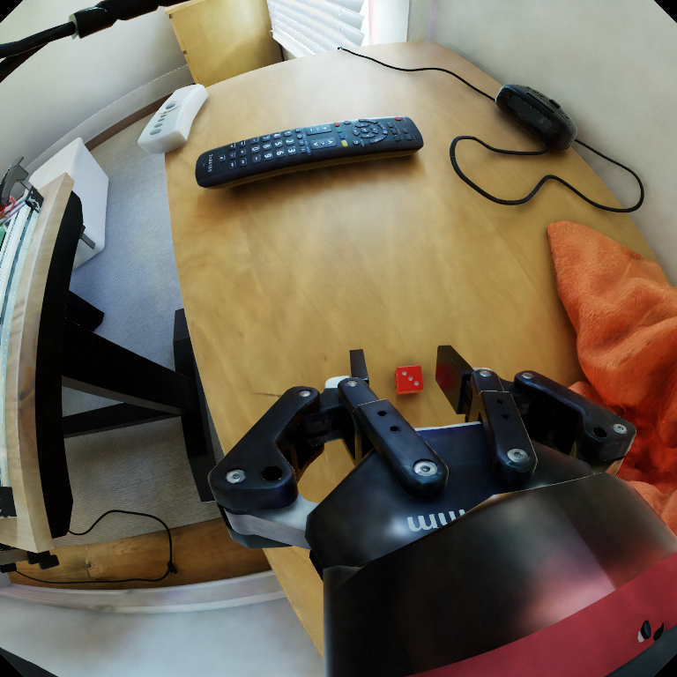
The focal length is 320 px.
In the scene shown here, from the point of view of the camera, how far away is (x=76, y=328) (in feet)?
1.350

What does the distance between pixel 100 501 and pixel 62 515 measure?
2.965ft

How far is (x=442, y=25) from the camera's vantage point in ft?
1.156

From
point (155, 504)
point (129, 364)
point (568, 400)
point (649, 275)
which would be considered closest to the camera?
point (568, 400)

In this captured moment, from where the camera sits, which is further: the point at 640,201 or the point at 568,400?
the point at 640,201

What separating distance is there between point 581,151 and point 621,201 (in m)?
0.087

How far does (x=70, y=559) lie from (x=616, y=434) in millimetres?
1715

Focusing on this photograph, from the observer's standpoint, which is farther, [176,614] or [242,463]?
[176,614]

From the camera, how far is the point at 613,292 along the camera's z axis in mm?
169

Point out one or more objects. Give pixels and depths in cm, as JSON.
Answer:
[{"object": "black cable", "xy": [524, 200], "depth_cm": 23.5}, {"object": "red die", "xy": [412, 374], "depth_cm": 19.2}, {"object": "white controller", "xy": [176, 128], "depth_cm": 27.6}, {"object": "black remote control", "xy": [307, 147], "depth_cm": 24.4}]

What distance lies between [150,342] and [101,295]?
0.408m

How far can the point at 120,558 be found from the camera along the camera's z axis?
0.805m

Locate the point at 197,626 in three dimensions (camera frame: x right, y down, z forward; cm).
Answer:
(-35.8, 72.9, 51.5)

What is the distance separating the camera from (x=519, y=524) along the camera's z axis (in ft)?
0.106

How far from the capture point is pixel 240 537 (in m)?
0.077

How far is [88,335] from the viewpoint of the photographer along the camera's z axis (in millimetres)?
443

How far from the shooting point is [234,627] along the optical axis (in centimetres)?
50.0

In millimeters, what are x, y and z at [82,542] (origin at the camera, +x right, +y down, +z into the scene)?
(-1051, 837, 813)
